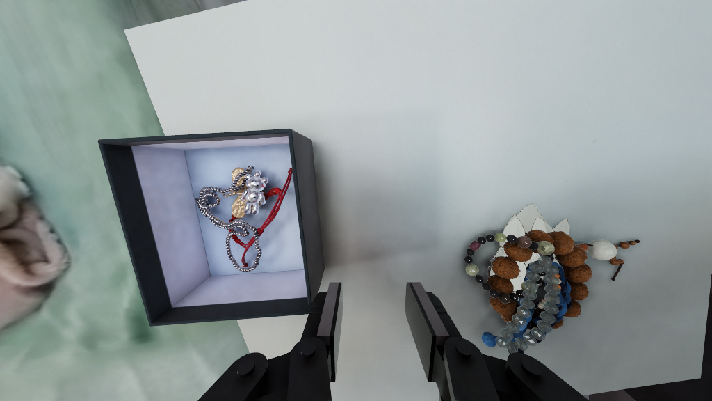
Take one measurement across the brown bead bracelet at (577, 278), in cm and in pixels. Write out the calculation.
Actual size ≈ 6.6 cm
Edges: (573, 317), (581, 243)
Size in pixels = sqrt((581 - 573)^2 + (317 - 243)^2) = 74 px
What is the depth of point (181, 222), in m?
0.158
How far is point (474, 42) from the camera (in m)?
0.160
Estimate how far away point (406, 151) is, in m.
0.174
